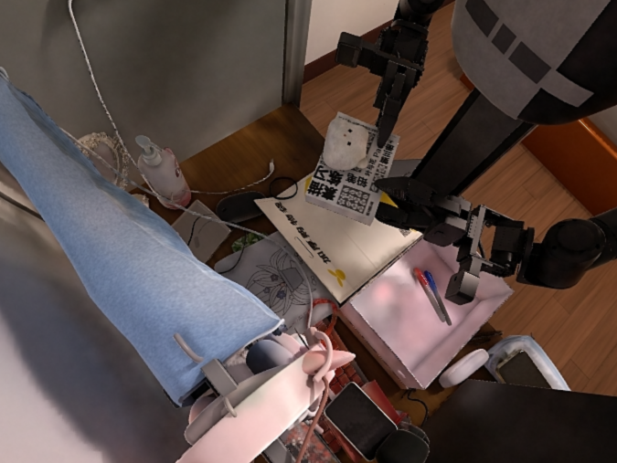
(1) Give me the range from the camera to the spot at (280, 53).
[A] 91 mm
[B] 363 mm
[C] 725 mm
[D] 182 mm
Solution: [C]
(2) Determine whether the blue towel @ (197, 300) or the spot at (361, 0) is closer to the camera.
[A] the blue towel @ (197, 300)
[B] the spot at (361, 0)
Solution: [A]
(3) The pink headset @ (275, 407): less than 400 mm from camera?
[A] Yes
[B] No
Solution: [A]
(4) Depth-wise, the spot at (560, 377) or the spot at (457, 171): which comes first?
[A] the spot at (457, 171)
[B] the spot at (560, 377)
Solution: [B]
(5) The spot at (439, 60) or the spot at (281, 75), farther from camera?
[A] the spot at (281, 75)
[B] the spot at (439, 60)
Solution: [B]
